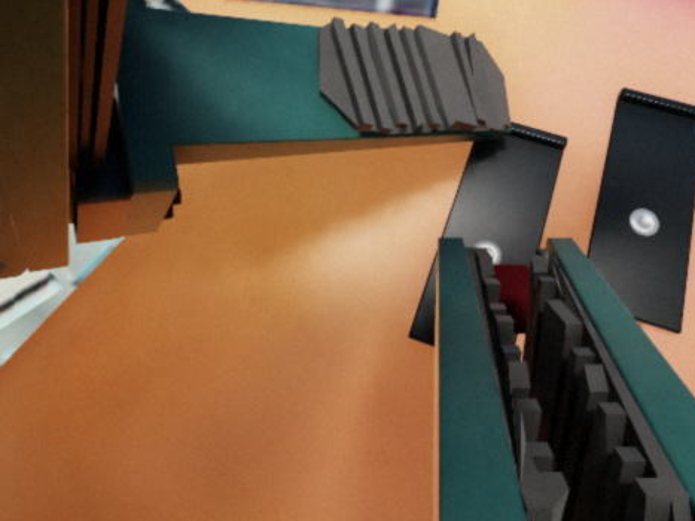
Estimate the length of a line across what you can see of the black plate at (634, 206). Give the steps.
Actual size ≈ 2.2 cm
Edge pixels: (596, 203), (693, 215)
Size in the image = √((693 - 596)² + (215 - 203)²) = 98 px
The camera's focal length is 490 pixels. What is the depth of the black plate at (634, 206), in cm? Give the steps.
Depth = focal length · actual size / size in the image = 490 · 2.2 / 98 = 11.0 cm
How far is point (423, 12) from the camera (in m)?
0.140
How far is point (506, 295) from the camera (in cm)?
9.7
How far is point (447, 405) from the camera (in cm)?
4.8
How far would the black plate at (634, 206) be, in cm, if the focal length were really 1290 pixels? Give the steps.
Depth = focal length · actual size / size in the image = 1290 · 2.2 / 98 = 29.0 cm
